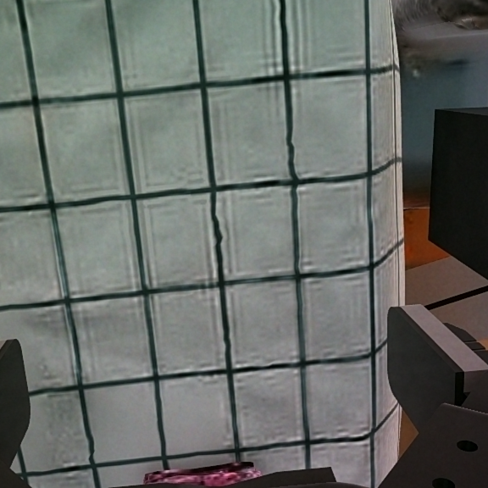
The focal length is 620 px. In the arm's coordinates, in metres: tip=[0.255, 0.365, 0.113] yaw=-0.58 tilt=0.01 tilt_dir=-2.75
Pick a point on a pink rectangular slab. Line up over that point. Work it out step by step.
Pink rectangular slab: pixel (228, 469)
Going straight down, the gripper lands at: (197, 216)
Error right in the image ≈ 0.006 m
Error up in the image ≈ -0.138 m
Image right, in the arm's axes = (cos(yaw), sin(yaw)) = (cos(-0.58), sin(-0.58)) = (0.836, -0.548)
Image up, in the arm's axes = (-sin(yaw), cos(yaw)) = (0.548, 0.836)
Move = error right * image right + error up * image up = 0.006 * (0.836, -0.548) + (-0.138) * (0.548, 0.836) = (-0.071, -0.119) m
New position = tip + move = (0.255, 0.365) + (-0.071, -0.119) = (0.184, 0.246) m
Distance to move = sqrt((-0.071)^2 + (-0.119)^2) = 0.139 m
Already lined up (within 0.02 m)? 0.139 >= 0.02, so no
